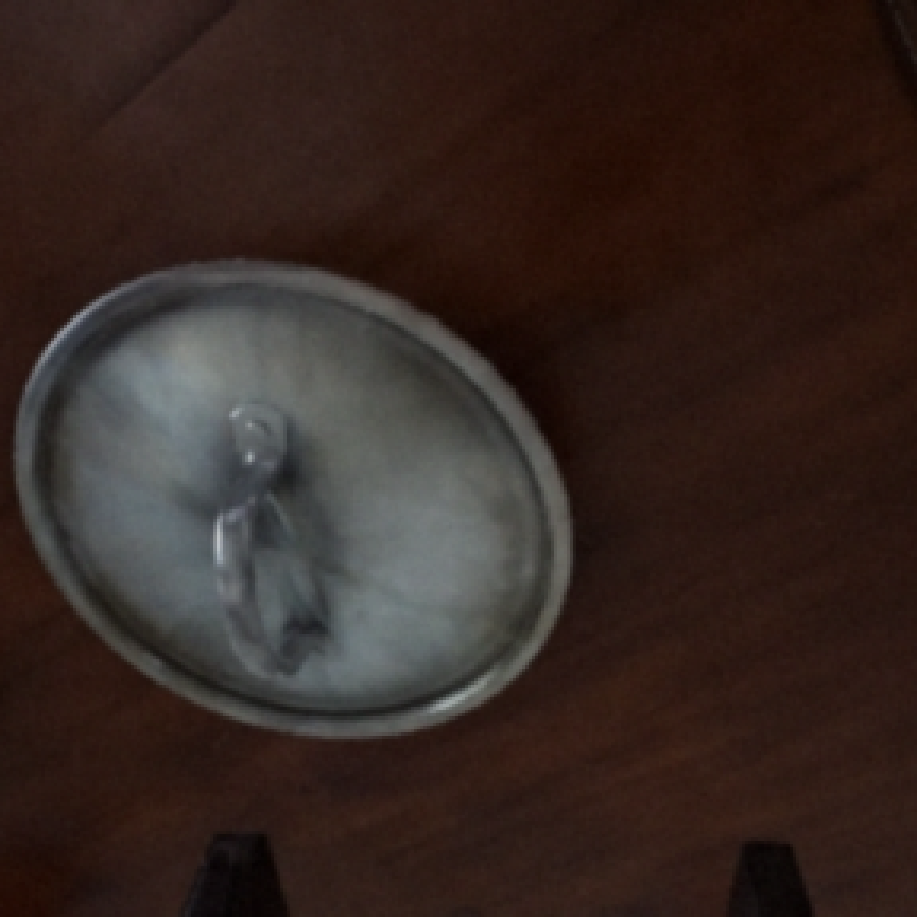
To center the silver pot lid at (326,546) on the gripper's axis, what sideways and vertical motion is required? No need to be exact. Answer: 7 centimetres left, then 5 centimetres down
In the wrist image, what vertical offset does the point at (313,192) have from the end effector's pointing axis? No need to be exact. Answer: 6 centimetres up
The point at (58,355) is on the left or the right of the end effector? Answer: left
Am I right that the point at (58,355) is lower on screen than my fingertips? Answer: no
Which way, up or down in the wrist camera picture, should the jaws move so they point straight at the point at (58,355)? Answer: up
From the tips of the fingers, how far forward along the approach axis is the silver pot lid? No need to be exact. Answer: 13 centimetres
